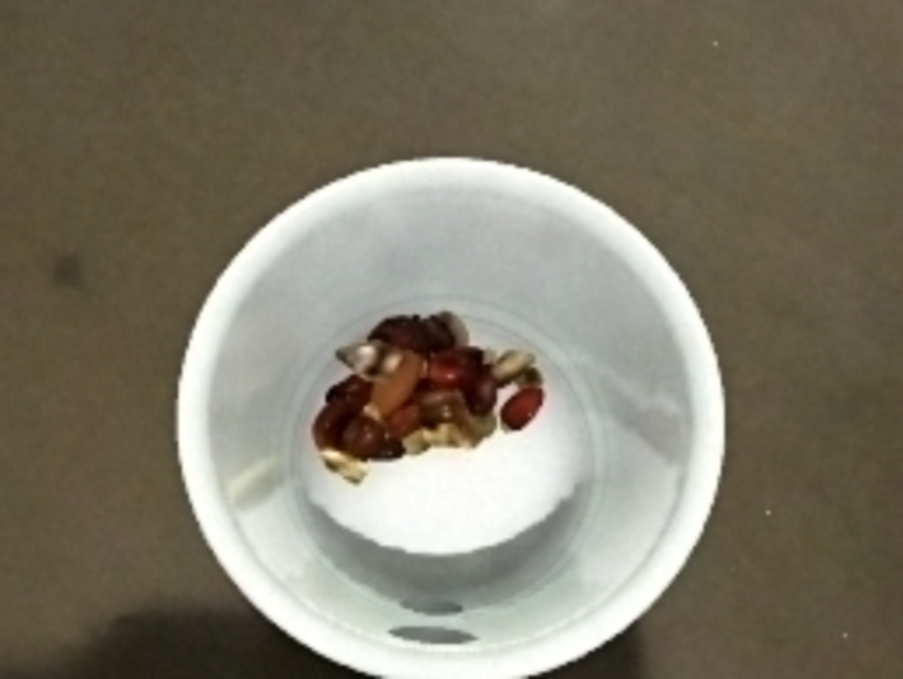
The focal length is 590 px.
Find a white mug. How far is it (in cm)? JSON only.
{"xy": [628, 390], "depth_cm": 12.6}
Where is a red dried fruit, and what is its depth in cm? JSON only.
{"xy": [456, 372], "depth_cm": 15.6}
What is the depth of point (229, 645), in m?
0.169
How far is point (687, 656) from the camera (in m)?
0.170
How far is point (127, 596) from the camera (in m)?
0.171
